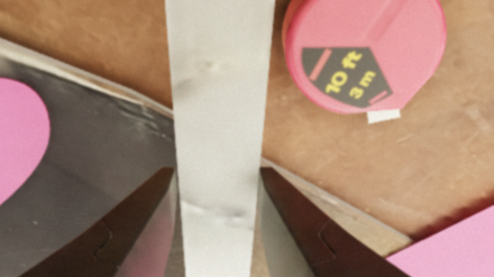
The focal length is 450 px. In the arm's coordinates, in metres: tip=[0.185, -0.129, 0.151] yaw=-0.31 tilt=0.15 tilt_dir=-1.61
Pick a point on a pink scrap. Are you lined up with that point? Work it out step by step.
Pink scrap: at (2, 144)
Spot straight below the gripper: (215, 55)
Offset right in the image ≈ -0.096 m
Offset up in the image ≈ -0.038 m
Image right, in the arm's axes = (cos(yaw), sin(yaw)) = (cos(-0.31), sin(-0.31)) = (0.952, -0.305)
Image up, in the arm's axes = (-sin(yaw), cos(yaw)) = (0.305, 0.952)
Move = offset right × image right + offset up × image up = -0.096 × (0.952, -0.305) + (-0.038) × (0.305, 0.952) = (-0.103, -0.007) m
New position = tip + move = (0.185, -0.129) + (-0.103, -0.007) = (0.082, -0.136) m
Distance to move = √((-0.103)² + (-0.007)²) = 0.103 m
Lined up (within 0.02 m)? 0.103 ≥ 0.02, so no
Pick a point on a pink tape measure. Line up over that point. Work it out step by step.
Pink tape measure: at (347, 64)
Spot straight below the gripper: (215, 55)
Offset right in the image ≈ 0.046 m
Offset up in the image ≈ 0.010 m (measured parallel to the ground, though from here the point appears below the landing spot)
Image right, in the arm's axes = (cos(yaw), sin(yaw)) = (cos(-0.31), sin(-0.31)) = (0.952, -0.305)
Image up, in the arm's axes = (-sin(yaw), cos(yaw)) = (0.305, 0.952)
Move = offset right × image right + offset up × image up = 0.046 × (0.952, -0.305) + 0.010 × (0.305, 0.952) = (0.047, -0.005) m
New position = tip + move = (0.185, -0.129) + (0.047, -0.005) = (0.232, -0.134) m
Distance to move = √(0.047² + (-0.005)²) = 0.047 m
Lined up already (within 0.02 m)? 0.047 ≥ 0.02, so no
